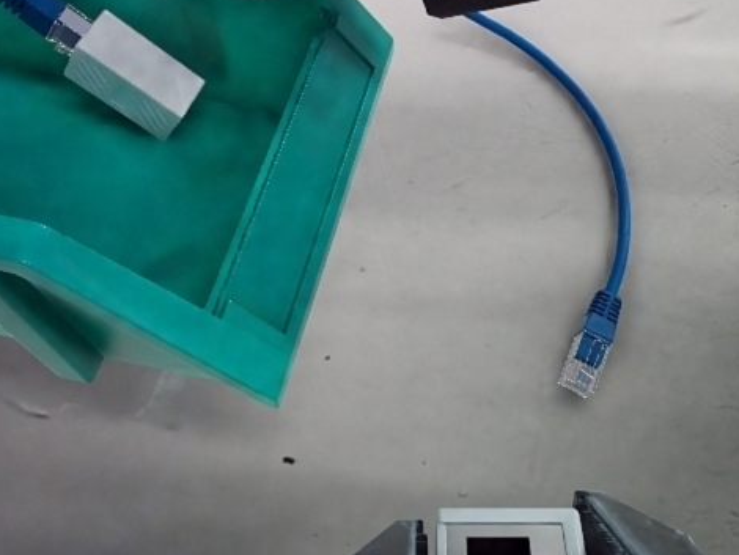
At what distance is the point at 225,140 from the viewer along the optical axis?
0.813 feet

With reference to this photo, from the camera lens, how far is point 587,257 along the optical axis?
0.299 meters

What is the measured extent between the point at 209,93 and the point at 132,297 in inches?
4.80

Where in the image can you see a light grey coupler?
[143,79]

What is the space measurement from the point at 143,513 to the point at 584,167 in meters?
0.226

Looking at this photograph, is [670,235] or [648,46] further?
[648,46]

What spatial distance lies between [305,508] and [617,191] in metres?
0.182

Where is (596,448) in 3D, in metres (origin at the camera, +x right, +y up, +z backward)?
(0.078, -0.059, -0.252)

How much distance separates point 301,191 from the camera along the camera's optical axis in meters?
0.192

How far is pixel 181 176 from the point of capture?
9.49 inches

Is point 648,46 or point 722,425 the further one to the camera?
point 648,46

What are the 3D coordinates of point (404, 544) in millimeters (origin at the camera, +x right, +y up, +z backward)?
(4, -31, -86)

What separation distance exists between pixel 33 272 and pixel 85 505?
0.145 metres

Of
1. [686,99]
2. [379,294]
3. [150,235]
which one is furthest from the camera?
[686,99]

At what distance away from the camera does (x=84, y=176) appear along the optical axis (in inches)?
9.54

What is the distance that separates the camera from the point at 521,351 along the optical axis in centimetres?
27.7

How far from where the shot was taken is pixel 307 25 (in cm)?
21.9

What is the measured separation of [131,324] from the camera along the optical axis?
0.151m

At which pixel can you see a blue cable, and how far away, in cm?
[66,27], 22.5 cm
